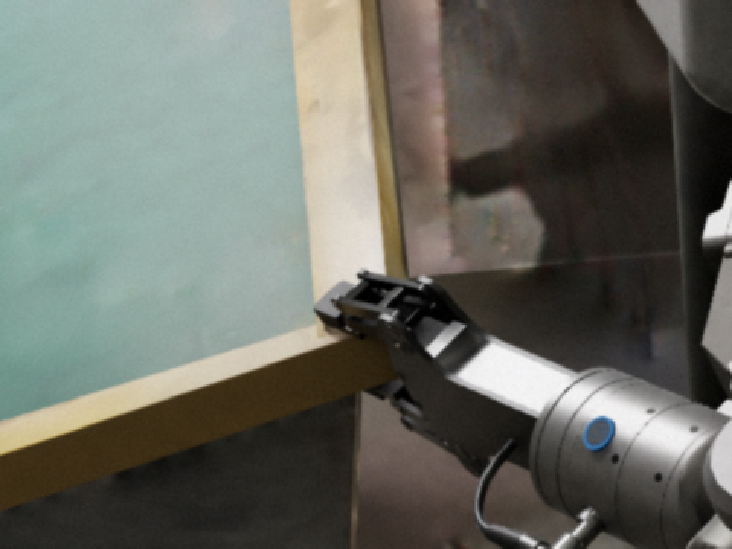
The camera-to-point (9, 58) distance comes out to 1.7 metres.
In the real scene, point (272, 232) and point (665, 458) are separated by 0.3 metres, point to point.
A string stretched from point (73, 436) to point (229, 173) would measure 0.2 metres.
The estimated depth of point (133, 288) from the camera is 1.5 metres.
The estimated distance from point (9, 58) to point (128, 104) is 0.1 metres.
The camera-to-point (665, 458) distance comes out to 1.2 metres.
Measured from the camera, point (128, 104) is 1.6 metres away.
